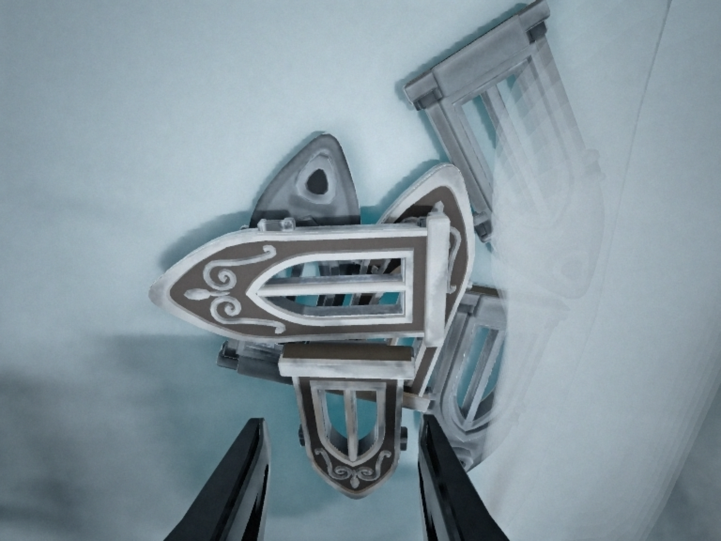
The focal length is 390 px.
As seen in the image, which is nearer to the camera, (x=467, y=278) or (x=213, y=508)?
(x=213, y=508)

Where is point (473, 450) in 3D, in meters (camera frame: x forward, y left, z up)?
(0.140, -0.040, -0.064)

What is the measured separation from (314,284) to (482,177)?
0.05m

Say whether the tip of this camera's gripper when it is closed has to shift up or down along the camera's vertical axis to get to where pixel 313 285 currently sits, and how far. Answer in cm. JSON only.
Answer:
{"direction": "up", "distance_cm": 4.5}

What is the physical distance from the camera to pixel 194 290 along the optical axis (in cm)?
10.0

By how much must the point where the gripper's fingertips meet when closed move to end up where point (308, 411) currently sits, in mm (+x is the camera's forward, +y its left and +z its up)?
(2, 11, 6)

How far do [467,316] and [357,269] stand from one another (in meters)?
0.04

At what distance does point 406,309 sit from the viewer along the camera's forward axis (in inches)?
4.03

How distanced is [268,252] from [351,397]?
0.155 feet

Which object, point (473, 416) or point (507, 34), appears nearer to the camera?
point (507, 34)

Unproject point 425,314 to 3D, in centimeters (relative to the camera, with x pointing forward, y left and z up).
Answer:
(10.3, -1.7, -1.2)

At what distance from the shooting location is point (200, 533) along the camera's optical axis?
0.250ft

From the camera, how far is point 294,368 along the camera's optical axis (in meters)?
0.10

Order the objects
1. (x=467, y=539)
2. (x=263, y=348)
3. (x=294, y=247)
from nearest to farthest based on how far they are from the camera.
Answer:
1. (x=467, y=539)
2. (x=294, y=247)
3. (x=263, y=348)

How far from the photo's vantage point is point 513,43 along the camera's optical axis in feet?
0.29

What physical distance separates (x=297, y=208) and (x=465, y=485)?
0.08 metres

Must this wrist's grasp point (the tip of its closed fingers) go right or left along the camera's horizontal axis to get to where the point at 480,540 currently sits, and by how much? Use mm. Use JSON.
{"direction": "right", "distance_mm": 27}

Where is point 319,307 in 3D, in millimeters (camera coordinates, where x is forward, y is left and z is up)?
(109, 11, -10)

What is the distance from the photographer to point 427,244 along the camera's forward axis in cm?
9.6

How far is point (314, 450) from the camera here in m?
0.13

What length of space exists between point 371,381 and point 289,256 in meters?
0.04

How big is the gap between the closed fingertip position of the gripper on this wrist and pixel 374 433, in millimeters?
15

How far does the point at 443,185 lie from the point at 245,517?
9.1 cm

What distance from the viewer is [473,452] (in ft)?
0.46

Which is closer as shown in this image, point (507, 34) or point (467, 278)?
point (507, 34)

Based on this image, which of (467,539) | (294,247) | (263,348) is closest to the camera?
(467,539)

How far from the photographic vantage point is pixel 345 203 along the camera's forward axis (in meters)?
0.10
